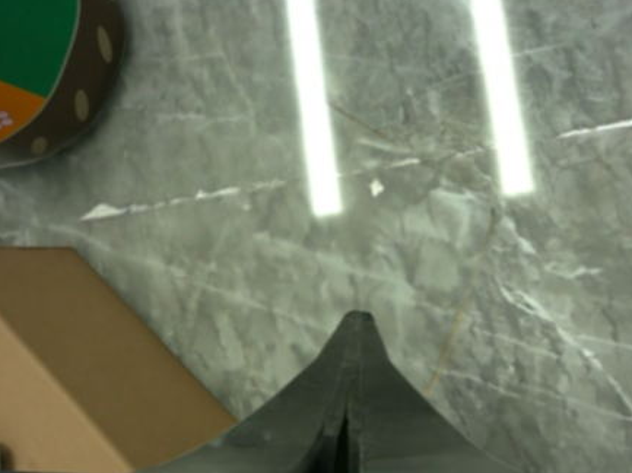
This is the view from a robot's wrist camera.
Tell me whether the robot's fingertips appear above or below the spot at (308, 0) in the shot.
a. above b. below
b
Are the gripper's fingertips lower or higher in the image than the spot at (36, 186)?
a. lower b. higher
a
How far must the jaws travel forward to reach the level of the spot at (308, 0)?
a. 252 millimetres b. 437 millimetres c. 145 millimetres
c
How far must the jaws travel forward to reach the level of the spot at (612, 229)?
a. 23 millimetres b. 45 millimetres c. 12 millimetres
b
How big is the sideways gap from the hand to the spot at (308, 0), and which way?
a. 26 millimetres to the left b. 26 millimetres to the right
a
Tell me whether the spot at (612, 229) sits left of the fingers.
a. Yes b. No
b
